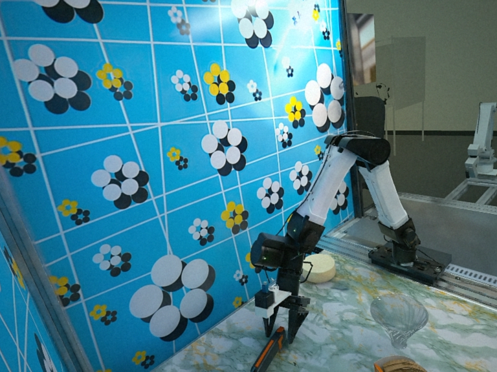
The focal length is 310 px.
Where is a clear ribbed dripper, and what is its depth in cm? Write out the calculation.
Pixel: (391, 316)
Edge pixels: (385, 293), (413, 333)
Span in pixels = sqrt((413 - 385)^2 + (333 - 293)^2) = 49 px
Physical span: about 10.0 cm
Depth = focal length * physical span / span in pixels = 310 * 10.0 / 49 = 63.3 cm
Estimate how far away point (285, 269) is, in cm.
71.9
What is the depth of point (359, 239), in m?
1.078
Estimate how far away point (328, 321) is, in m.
0.741
